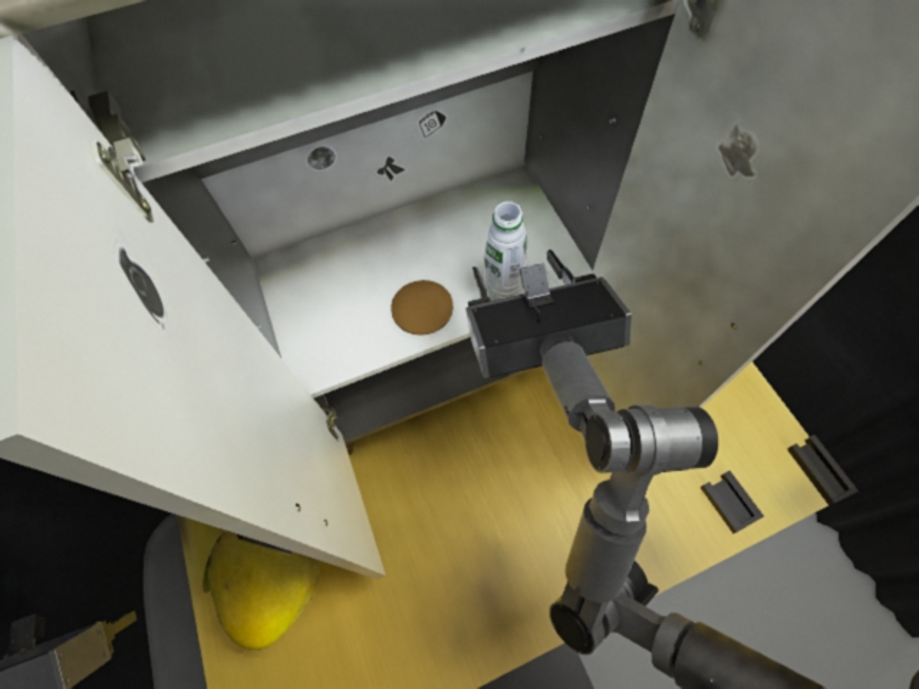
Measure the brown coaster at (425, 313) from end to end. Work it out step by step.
Physical size ≈ 9.5 cm
Endpoints: (392, 315), (452, 300)
Apparent size = √((452 - 392)² + (315 - 300)²) = 62 px
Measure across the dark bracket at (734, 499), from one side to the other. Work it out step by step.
Physical size ≈ 6.6 cm
Endpoints: (716, 512), (746, 491)
Apparent size = √((746 - 716)² + (512 - 491)²) = 37 px
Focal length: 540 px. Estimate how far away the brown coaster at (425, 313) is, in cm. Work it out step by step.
Distance = focal length × physical size / apparent size = 540 × 9.5 / 62 = 82.7 cm
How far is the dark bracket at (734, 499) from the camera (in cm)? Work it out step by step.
Distance = focal length × physical size / apparent size = 540 × 6.6 / 37 = 96.3 cm
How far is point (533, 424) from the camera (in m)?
1.077
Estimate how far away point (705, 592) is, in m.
1.592
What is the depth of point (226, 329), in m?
0.478
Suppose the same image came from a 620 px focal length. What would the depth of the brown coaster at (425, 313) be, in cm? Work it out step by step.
Distance = focal length × physical size / apparent size = 620 × 9.5 / 62 = 95.0 cm
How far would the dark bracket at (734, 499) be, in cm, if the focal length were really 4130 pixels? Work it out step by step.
Distance = focal length × physical size / apparent size = 4130 × 6.6 / 37 = 736.7 cm
